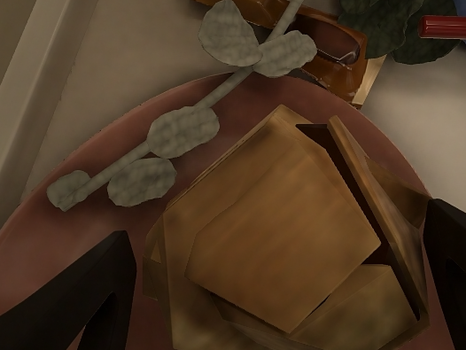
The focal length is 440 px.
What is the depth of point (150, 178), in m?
0.148
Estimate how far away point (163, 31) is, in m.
0.192
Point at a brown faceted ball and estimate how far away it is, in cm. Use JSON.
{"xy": [242, 253], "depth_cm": 8.7}
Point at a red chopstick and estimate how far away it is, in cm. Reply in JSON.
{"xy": [458, 25], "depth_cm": 15.2}
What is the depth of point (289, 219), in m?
0.090
